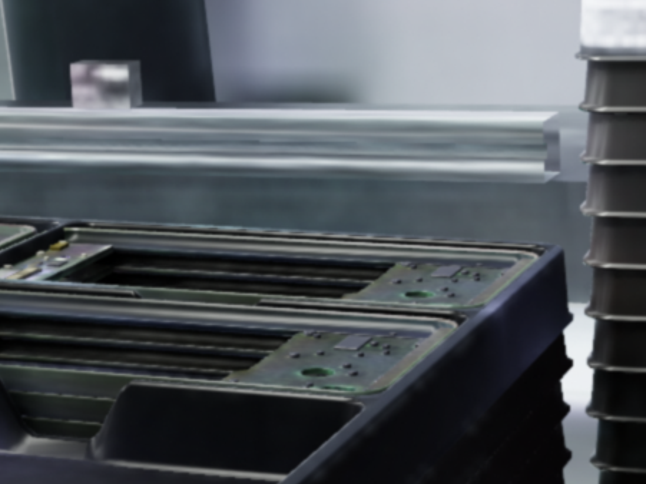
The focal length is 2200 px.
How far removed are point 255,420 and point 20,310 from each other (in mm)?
135

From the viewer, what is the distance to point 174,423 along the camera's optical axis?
0.55 m

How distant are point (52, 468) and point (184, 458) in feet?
0.11

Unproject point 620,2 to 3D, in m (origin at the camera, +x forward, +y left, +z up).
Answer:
(0.712, -0.096, 0.078)

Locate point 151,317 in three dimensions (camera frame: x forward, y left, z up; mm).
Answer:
(639, 50, -22)

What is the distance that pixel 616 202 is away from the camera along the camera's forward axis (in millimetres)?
727

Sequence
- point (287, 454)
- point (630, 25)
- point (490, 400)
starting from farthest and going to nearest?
point (630, 25) → point (490, 400) → point (287, 454)

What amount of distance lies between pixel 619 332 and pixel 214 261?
13.7 cm

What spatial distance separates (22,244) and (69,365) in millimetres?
85

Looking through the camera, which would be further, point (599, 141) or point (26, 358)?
point (599, 141)

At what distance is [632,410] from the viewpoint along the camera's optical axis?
74.1 centimetres

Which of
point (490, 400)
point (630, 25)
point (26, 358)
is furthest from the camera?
point (630, 25)

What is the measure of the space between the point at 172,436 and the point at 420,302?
12.9cm

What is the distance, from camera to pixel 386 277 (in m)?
0.69

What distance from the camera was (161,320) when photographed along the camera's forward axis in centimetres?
63.6

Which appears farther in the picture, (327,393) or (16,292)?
(16,292)

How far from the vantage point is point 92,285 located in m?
0.66

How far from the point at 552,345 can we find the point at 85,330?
147mm

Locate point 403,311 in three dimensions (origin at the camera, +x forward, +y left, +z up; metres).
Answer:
(0.623, -0.023, -0.020)

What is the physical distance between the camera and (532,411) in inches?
25.78

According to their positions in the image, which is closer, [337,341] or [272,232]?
[337,341]

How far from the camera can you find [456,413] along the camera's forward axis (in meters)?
0.58

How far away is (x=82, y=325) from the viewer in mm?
650
